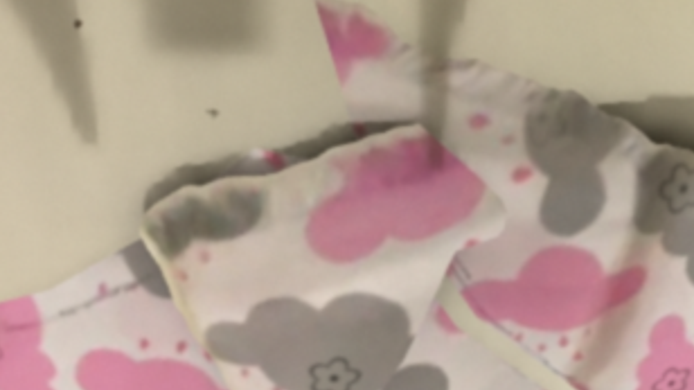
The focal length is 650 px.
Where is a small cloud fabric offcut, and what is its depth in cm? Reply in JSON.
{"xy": [370, 210], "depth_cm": 16.8}
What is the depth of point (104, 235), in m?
0.18
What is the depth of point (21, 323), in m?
0.19
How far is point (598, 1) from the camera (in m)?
0.15
